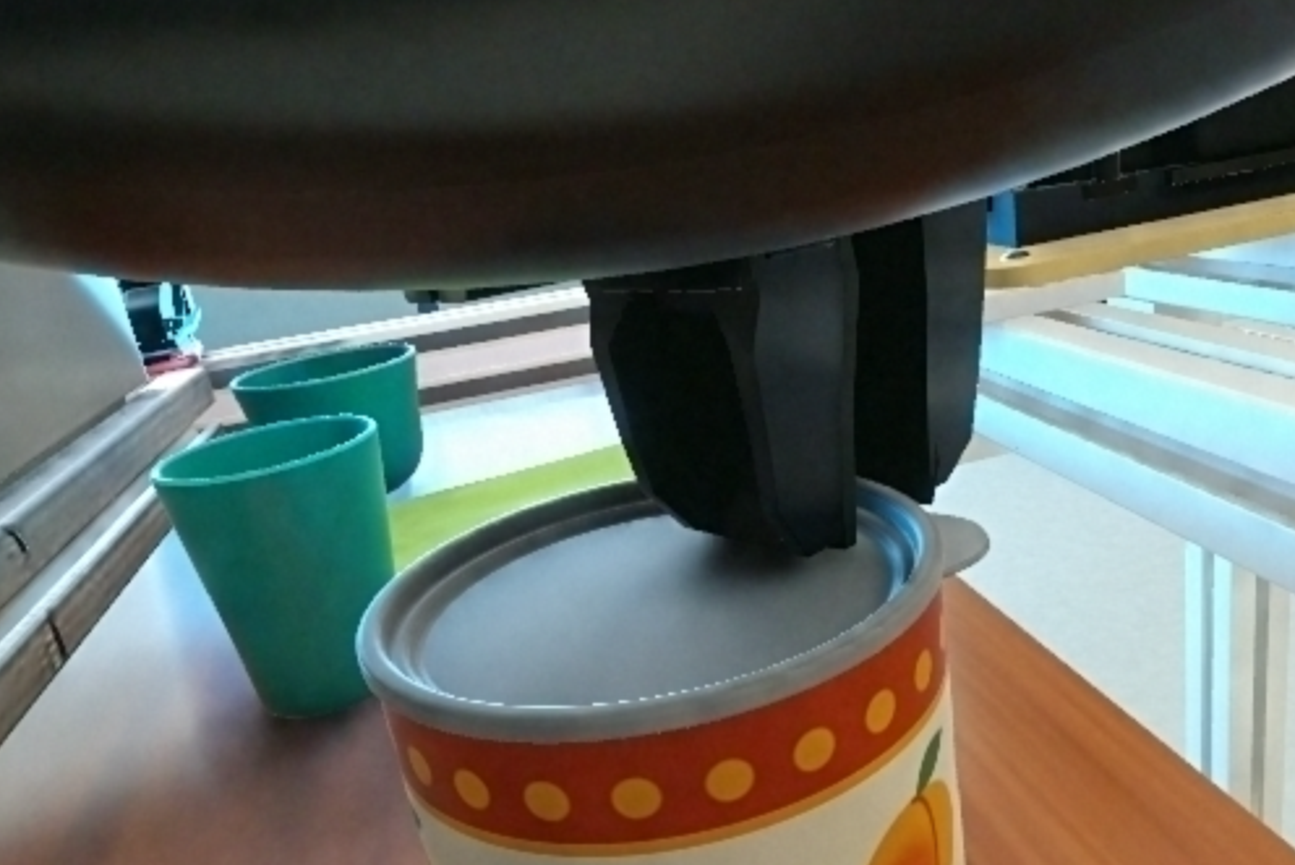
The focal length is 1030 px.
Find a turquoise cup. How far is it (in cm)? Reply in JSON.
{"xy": [275, 516], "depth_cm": 18.8}
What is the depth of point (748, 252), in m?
0.061
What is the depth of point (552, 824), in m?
0.092
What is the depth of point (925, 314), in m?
0.122
